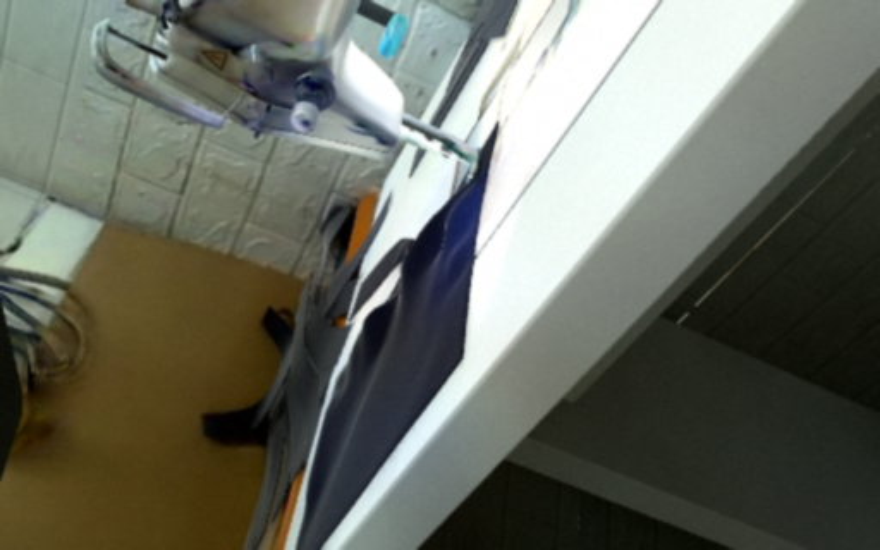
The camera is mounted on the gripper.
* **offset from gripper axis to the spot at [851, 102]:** 7.3 inches right, 3.9 inches down
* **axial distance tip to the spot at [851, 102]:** 14.9 inches
